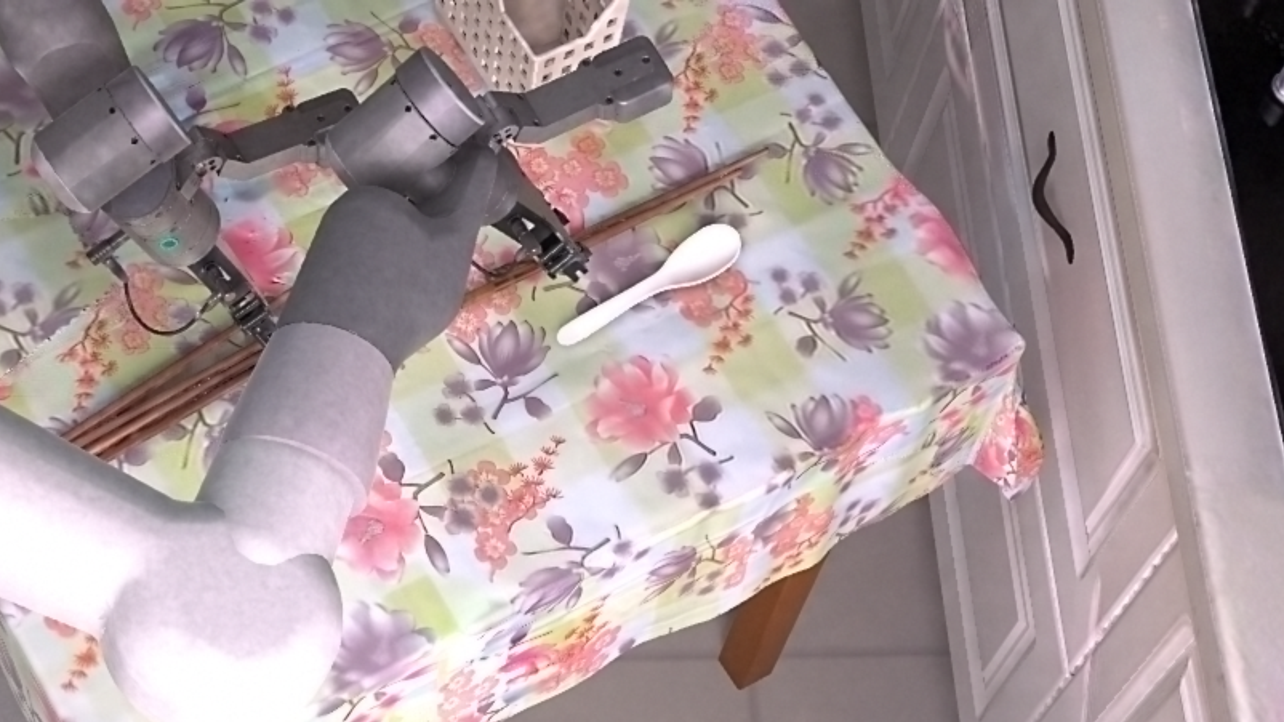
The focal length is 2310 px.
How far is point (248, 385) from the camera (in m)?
1.274
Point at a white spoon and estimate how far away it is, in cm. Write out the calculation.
Position in the image: (713, 255)
Endpoints: (571, 344), (738, 232)
Size in pixels = √((738 − 571)² + (344 − 232)²) = 201 px
Real size ≈ 16.0 cm
Distance = focal length × real size ÷ size in pixels = 2310 × 16.0 ÷ 201 = 183.9 cm
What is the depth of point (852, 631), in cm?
249.6
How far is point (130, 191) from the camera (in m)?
1.461
